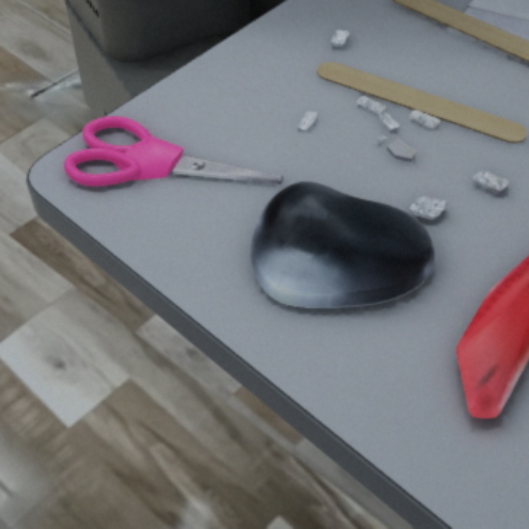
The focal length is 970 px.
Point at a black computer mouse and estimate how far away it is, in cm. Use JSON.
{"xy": [387, 255], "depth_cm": 53.2}
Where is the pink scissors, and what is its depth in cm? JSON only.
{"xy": [144, 164], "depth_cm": 60.9}
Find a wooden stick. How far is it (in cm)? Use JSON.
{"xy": [525, 48], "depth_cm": 68.7}
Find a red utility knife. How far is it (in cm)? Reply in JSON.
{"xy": [523, 313], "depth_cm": 51.2}
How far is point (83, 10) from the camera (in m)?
1.34
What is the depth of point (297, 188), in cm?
55.5
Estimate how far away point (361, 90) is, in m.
0.66
